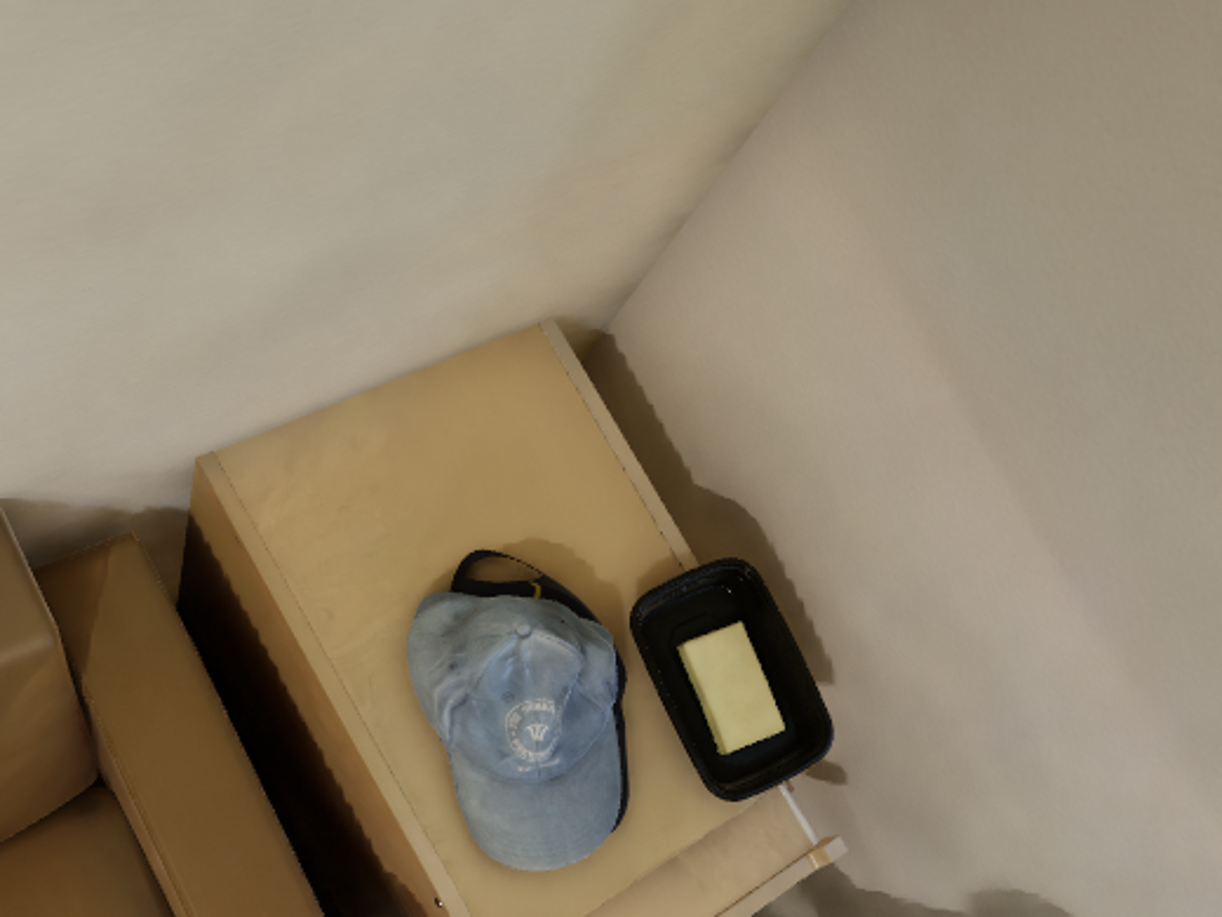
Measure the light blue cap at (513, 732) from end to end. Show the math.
Real size: about 24.9 cm
Edge pixels: (510, 597), (518, 869)
Size in the image = sqrt((518 - 510)^2 + (869 - 597)^2) = 272 px
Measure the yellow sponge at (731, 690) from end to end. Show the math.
Real size: about 11.6 cm
Edge pixels: (707, 632), (753, 742)
Size in the image = sqrt((753 - 707)^2 + (742 - 632)^2) = 119 px
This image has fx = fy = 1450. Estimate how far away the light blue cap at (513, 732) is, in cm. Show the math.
Depth = focal length * real size / size in the image = 1450 * 24.9 / 272 = 132.7 cm
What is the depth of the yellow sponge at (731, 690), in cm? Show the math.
Depth = focal length * real size / size in the image = 1450 * 11.6 / 119 = 141.3 cm
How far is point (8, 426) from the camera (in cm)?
106.5
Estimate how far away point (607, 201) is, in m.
1.260
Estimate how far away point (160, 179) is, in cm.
83.6
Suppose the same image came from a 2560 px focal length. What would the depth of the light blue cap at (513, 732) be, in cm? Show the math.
Depth = focal length * real size / size in the image = 2560 * 24.9 / 272 = 234.4 cm
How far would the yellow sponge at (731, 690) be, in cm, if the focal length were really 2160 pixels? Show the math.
Depth = focal length * real size / size in the image = 2160 * 11.6 / 119 = 210.6 cm
